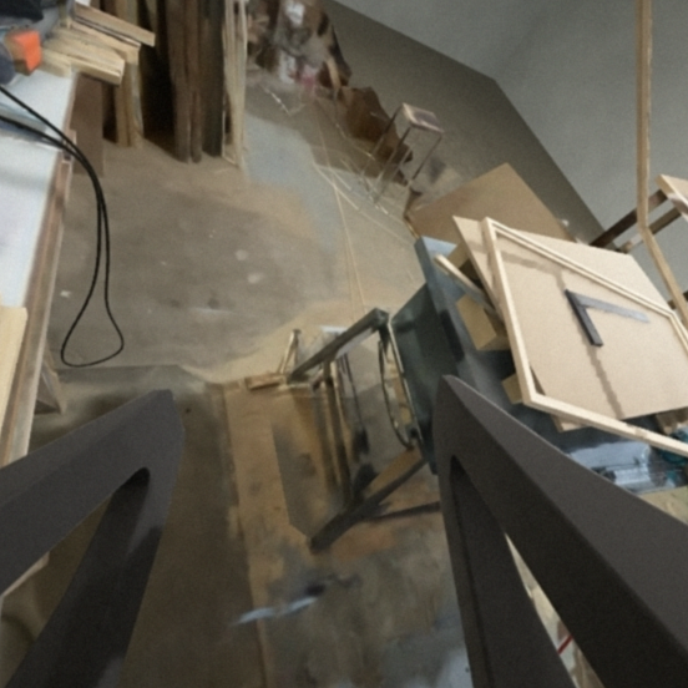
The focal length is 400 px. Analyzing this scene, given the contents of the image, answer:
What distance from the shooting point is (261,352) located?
1.537 meters

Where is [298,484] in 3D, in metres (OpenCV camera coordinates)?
(-0.147, 0.463, 1.337)

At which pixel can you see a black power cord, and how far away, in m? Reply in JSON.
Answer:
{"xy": [99, 200], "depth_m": 0.659}

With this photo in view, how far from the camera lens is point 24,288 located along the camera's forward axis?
1.483 feet

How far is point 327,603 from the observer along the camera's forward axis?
1190 mm

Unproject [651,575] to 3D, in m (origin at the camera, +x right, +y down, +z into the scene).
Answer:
(0.022, 0.016, 0.028)

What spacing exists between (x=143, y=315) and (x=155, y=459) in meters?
1.490

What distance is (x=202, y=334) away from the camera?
146.7 cm

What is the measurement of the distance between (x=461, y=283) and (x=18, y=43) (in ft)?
2.473

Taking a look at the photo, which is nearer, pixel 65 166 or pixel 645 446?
pixel 65 166

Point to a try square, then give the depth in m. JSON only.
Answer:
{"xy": [582, 313], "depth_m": 0.795}

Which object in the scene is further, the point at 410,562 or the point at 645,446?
the point at 410,562

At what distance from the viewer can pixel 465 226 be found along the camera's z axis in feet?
2.564

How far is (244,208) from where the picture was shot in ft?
6.243

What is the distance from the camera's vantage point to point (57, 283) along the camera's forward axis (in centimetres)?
133.5

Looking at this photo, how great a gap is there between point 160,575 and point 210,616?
168 mm

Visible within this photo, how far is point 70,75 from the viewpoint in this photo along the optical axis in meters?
0.658

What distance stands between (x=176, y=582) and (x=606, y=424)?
107.5cm

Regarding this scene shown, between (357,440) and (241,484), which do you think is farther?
(357,440)
